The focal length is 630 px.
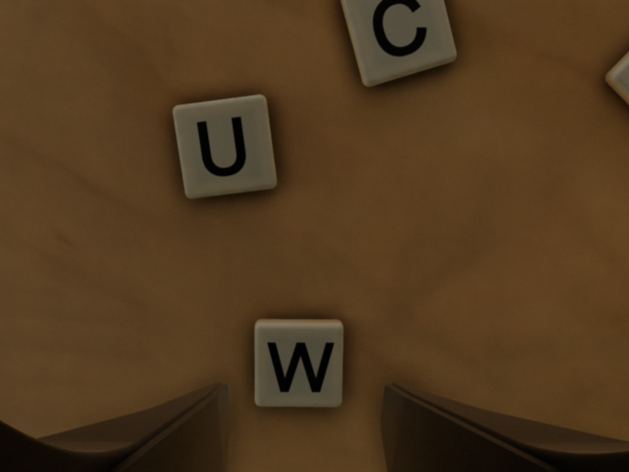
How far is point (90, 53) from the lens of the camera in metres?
0.12

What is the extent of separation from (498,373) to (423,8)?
0.08 meters

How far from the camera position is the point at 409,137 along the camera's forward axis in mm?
131

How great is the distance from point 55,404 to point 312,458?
0.06 metres

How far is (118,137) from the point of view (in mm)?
128

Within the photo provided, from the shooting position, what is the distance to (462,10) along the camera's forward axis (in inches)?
4.99

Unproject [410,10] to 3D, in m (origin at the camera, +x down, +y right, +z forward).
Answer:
(-0.043, 0.018, 0.122)

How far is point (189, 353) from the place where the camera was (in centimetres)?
13.6

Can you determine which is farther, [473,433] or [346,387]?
[346,387]

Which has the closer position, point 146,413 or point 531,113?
point 146,413

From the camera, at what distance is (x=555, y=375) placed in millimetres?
141

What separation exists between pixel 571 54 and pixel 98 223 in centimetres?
10.2

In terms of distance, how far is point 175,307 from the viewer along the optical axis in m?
0.14

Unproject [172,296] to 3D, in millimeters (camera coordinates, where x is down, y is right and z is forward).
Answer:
(13, -30, 134)

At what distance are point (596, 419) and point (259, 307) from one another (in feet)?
0.26

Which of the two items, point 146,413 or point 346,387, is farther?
point 346,387

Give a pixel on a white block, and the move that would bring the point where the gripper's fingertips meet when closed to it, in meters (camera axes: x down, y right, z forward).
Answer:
(315, 346), offset (-0.009, 0.002, 0.012)

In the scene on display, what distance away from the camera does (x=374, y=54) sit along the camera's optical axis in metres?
0.12
